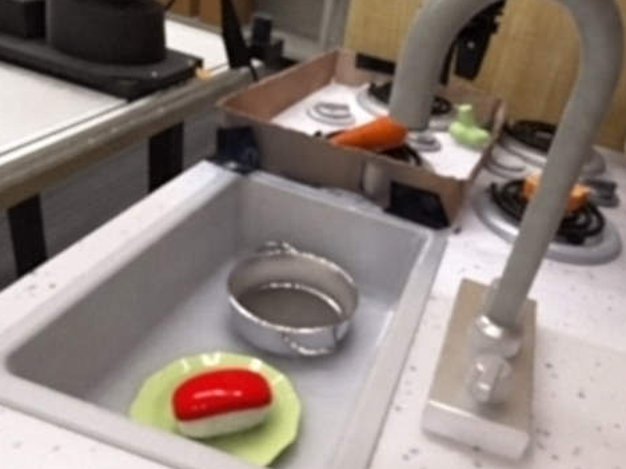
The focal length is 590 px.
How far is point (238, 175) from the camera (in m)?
0.466
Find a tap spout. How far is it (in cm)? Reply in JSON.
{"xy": [523, 261], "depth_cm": 29.6}
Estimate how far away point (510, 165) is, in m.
0.597
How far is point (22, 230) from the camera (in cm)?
107.3
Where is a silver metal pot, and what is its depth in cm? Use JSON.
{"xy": [287, 318], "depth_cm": 43.8}
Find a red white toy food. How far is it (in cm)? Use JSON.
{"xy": [239, 390], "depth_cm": 32.7}
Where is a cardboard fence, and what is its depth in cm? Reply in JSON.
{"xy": [355, 170], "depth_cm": 46.7}
